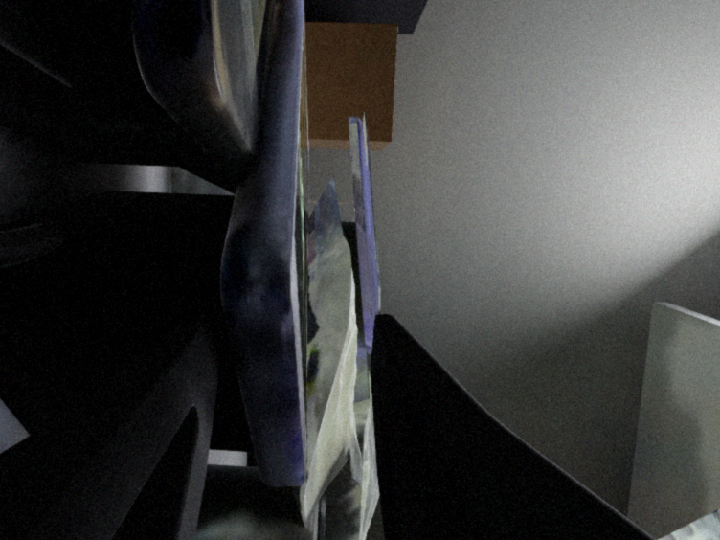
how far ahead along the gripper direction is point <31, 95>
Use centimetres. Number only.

4.2

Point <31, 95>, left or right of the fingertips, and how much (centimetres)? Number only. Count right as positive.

-5.7

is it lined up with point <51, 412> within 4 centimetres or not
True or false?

False

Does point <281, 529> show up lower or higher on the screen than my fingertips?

Lower

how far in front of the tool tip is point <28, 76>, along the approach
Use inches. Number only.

1.3

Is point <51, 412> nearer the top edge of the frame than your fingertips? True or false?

False

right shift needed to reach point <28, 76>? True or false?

False

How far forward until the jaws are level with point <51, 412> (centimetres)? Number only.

2.7

